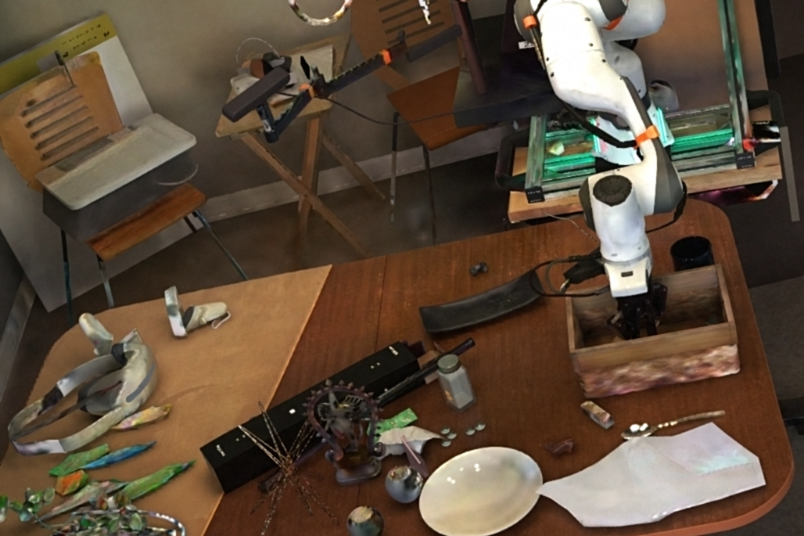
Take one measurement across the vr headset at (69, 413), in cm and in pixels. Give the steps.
Real size: about 33.3 cm
Edges: (16, 451), (154, 355)
Apparent size = sqrt((154 - 16)^2 + (451 - 355)^2) = 168 px
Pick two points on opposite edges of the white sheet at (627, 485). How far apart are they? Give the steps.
Real size: about 32.6 cm
Edges: (564, 507), (742, 446)
Apparent size = sqrt((742 - 564)^2 + (507 - 446)^2) = 188 px
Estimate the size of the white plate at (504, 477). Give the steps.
Real size: about 21.9 cm
Edges: (420, 512), (541, 472)
Apparent size = sqrt((541 - 420)^2 + (512 - 472)^2) = 127 px
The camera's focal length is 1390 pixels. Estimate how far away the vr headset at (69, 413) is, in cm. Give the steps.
Distance = focal length * real size / apparent size = 1390 * 33.3 / 168 = 275.5 cm
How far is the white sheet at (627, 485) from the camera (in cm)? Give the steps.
Distance = focal length * real size / apparent size = 1390 * 32.6 / 188 = 241.0 cm
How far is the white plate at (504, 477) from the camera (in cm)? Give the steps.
Distance = focal length * real size / apparent size = 1390 * 21.9 / 127 = 239.7 cm
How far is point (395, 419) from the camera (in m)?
2.646
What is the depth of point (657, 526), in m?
2.281
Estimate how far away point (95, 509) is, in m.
2.625
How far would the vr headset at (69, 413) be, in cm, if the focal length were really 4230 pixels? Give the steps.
Distance = focal length * real size / apparent size = 4230 * 33.3 / 168 = 838.4 cm
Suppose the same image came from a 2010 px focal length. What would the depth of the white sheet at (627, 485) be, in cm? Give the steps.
Distance = focal length * real size / apparent size = 2010 * 32.6 / 188 = 348.5 cm
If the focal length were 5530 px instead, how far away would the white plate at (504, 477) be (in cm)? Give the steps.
Distance = focal length * real size / apparent size = 5530 * 21.9 / 127 = 953.6 cm
